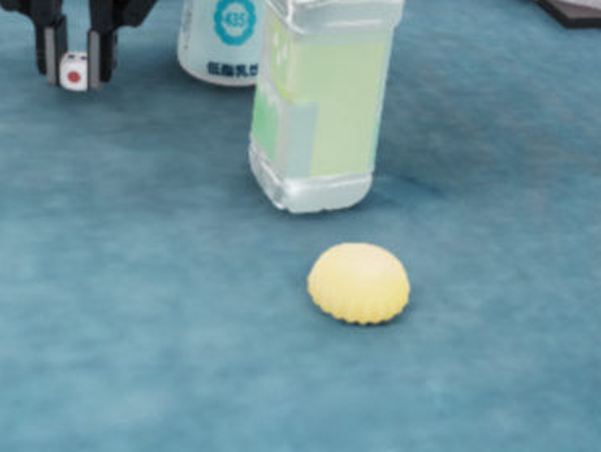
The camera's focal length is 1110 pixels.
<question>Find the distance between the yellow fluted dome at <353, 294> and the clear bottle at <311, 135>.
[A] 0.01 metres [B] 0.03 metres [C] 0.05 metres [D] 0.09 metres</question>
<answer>D</answer>
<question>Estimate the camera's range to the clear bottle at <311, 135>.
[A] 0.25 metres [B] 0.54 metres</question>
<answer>B</answer>
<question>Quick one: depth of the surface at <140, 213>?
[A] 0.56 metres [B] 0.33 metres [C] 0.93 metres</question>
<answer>A</answer>
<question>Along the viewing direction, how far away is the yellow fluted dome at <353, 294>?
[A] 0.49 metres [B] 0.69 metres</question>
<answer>A</answer>
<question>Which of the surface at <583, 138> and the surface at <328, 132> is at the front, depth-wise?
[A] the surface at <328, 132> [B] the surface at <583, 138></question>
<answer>A</answer>
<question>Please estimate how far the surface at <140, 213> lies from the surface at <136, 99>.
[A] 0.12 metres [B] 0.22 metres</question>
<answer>A</answer>
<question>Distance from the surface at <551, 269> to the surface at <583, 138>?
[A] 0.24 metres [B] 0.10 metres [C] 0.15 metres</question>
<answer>C</answer>
